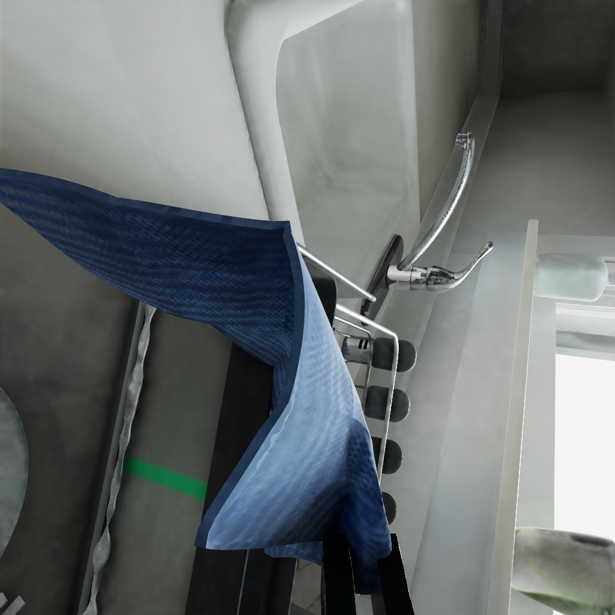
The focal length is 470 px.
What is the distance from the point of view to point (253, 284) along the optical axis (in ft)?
0.482

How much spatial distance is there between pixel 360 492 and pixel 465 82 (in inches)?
71.74

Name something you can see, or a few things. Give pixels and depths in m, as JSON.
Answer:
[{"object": "faucet", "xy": [391, 275], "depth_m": 0.842}, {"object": "blue cloth", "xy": [191, 273], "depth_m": 0.143}]

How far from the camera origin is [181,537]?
0.252 m

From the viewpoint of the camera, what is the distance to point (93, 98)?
28.1 centimetres

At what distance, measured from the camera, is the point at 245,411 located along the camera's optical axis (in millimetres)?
242

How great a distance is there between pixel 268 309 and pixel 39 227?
7.4 cm

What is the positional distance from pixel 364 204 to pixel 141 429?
78.1 centimetres

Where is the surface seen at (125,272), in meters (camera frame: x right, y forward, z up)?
(-0.057, 0.148, 0.011)

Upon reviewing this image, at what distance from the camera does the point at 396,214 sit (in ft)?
3.092

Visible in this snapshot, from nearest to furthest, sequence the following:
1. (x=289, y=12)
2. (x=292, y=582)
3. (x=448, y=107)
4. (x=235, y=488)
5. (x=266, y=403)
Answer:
1. (x=235, y=488)
2. (x=266, y=403)
3. (x=292, y=582)
4. (x=289, y=12)
5. (x=448, y=107)

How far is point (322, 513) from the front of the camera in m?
0.127

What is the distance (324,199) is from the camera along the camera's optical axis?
3.282 ft

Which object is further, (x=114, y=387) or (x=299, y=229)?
(x=299, y=229)

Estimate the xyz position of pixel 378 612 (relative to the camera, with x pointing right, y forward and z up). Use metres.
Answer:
(0.018, 0.119, -0.077)

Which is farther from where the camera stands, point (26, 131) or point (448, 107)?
point (448, 107)

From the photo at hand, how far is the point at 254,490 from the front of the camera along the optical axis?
94 mm

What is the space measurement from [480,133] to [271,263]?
1.770 m
